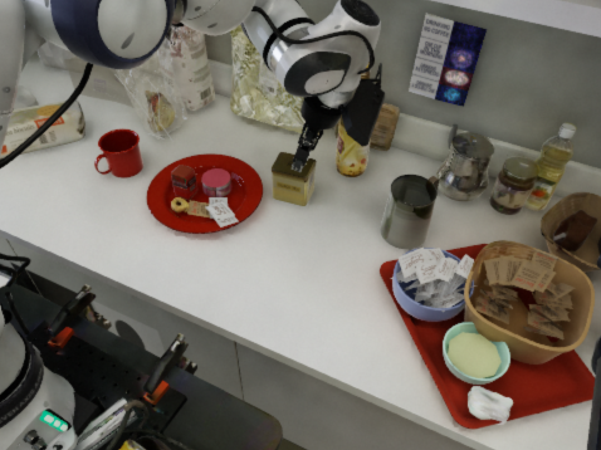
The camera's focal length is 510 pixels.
How far away from the viewer does the basket @ (567, 284) sit? Measure in metres.
Answer:
0.936 m
Straight-line distance, the spot at (441, 254) to the metal milk pitcher @ (414, 194)? Measure in metres.
Answer:
0.175 m
Compared with the spot at (441, 254), is the spot at (54, 273) closer to the camera?
Answer:
No
I need to know which of the spot at (235, 77) and the spot at (82, 283) is farther from the camera.
Answer:
The spot at (235, 77)
I'd like the distance from the camera to the spot at (69, 292). Measure in metres.
Answer:
1.213 m
